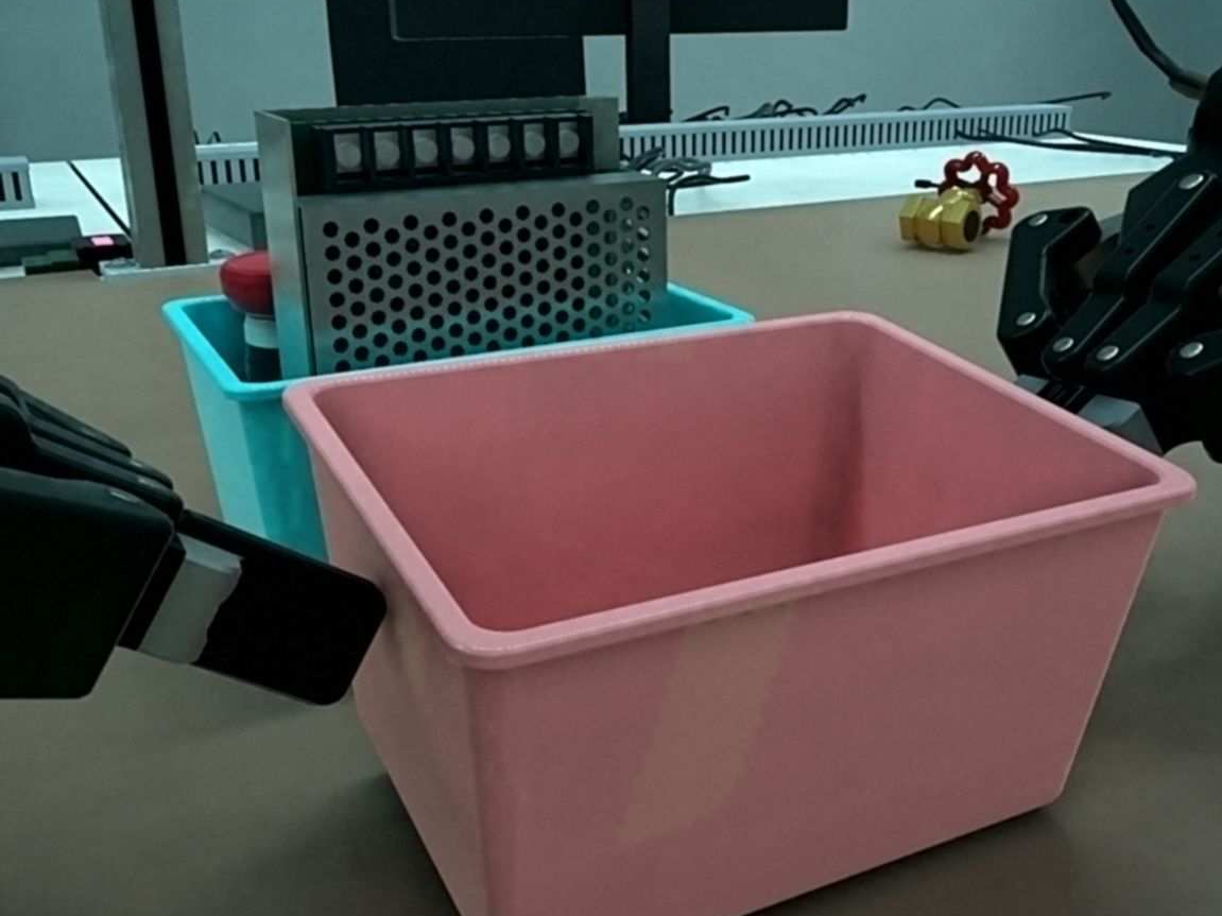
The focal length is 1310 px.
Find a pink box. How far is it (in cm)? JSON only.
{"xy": [719, 540], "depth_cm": 31.5}
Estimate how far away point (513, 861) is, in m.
0.198
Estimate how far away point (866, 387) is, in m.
0.315
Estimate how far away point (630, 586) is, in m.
0.307
